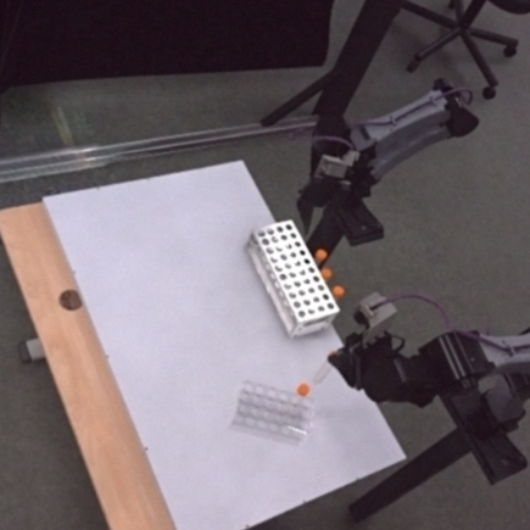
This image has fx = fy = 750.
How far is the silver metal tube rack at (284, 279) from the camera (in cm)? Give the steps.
Actual span ~ 25.8 cm
Edges: (265, 225), (316, 331)
Span in the image = sqrt((316 - 265)**2 + (331 - 225)**2) = 118 px
Distance from the camera = focal length * actual span / span in the image = 750 * 25.8 / 118 = 164.0 cm
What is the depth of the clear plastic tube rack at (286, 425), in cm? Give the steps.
Actual span ~ 16.5 cm
Edges: (230, 402), (312, 424)
Span in the image = sqrt((312 - 230)**2 + (424 - 402)**2) = 85 px
Distance from the camera = focal length * actual span / span in the image = 750 * 16.5 / 85 = 145.6 cm
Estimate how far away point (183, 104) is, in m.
2.820
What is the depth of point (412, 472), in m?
1.837
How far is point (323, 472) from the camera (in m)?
1.463
